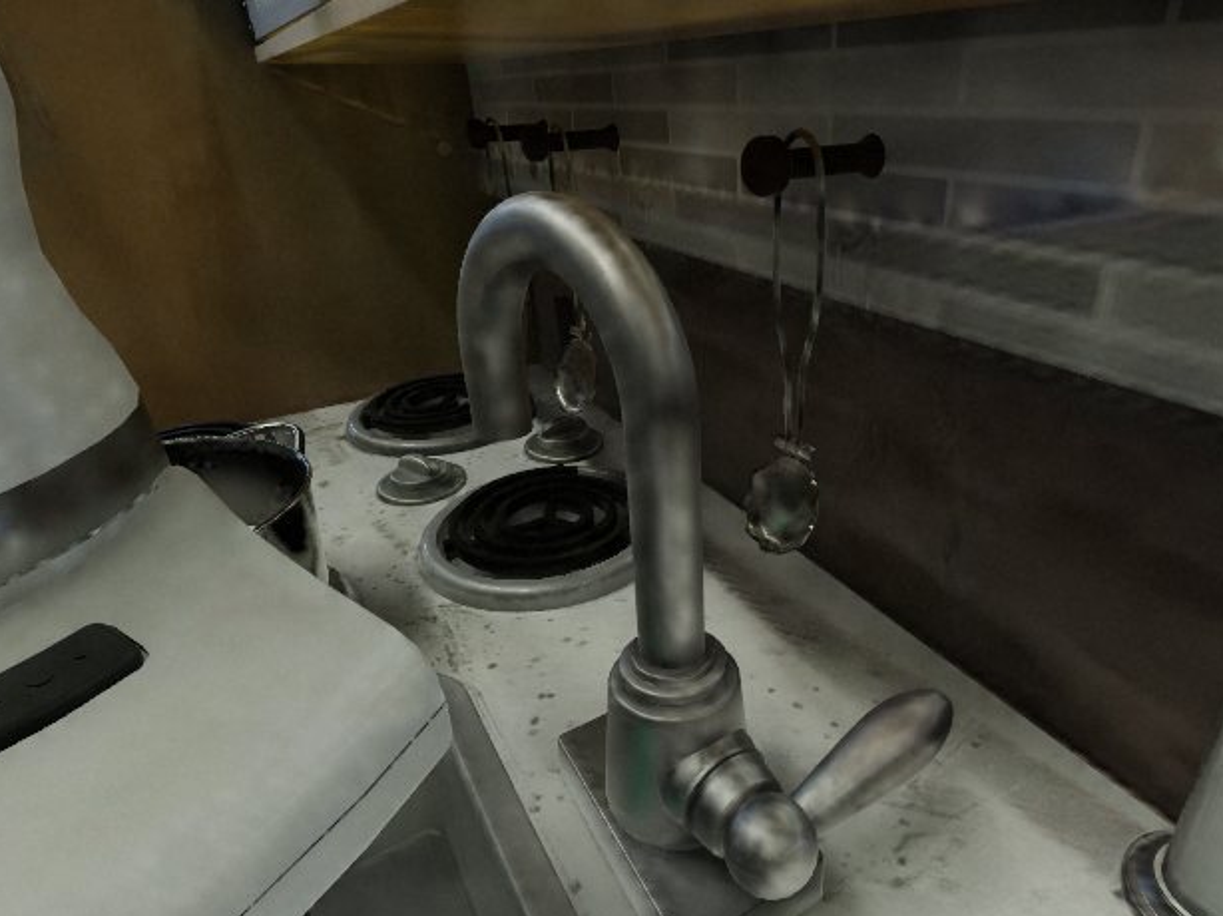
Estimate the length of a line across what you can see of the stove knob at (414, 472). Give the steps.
Actual size ≈ 3.7 cm
Edge pixels: (390, 472), (450, 472)
Size in the image = 450 - 390 = 60 px
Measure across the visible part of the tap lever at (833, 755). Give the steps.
Actual size ≈ 6.7 cm
Edge pixels: (725, 860), (898, 693)
Size in the image = sqrt((898 - 725)^2 + (860 - 693)^2) = 240 px
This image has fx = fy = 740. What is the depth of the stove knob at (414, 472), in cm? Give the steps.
Distance = focal length * actual size / size in the image = 740 * 3.7 / 60 = 45.6 cm
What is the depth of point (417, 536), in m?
0.411
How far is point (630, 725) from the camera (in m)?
0.204
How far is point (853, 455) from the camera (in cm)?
33.1
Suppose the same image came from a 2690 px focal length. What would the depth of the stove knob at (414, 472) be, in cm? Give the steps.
Distance = focal length * actual size / size in the image = 2690 * 3.7 / 60 = 165.9 cm
